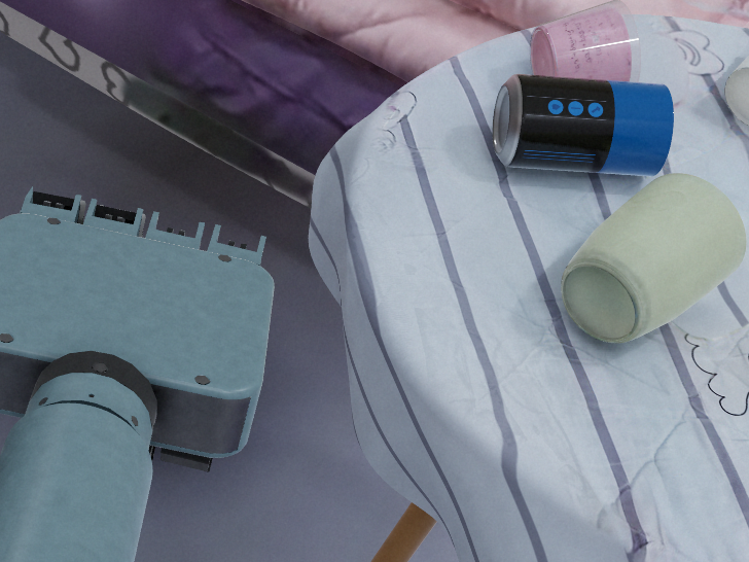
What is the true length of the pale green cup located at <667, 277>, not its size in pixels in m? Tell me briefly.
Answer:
Around 0.126 m long.
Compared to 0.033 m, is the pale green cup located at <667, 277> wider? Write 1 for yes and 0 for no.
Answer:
1
